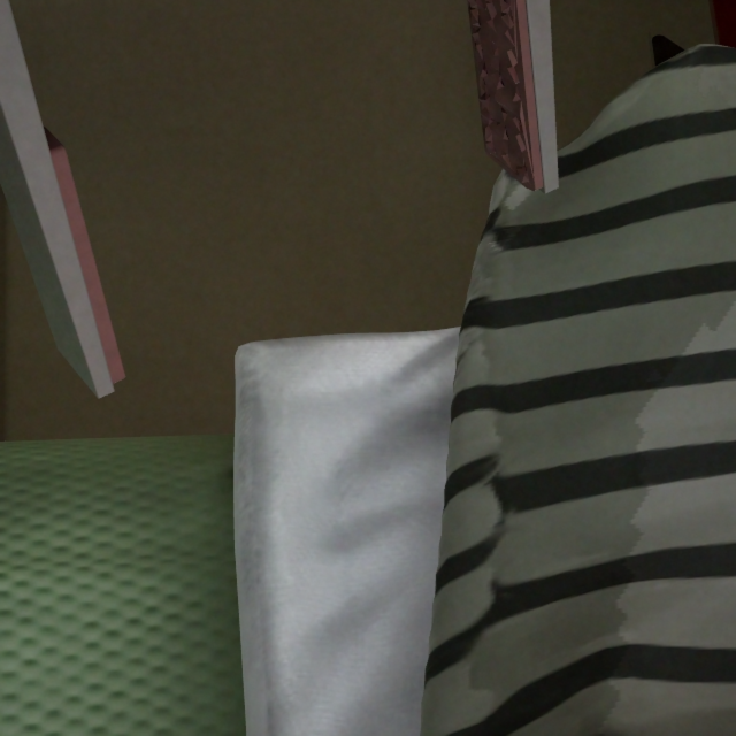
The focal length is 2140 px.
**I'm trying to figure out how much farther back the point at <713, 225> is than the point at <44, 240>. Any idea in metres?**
0.155m

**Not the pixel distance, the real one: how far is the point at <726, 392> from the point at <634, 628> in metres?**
0.079m

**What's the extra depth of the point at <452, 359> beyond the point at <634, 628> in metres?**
0.122m

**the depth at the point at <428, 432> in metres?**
0.549m

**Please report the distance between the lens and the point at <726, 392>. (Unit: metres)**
0.498m

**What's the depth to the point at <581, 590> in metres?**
0.457m

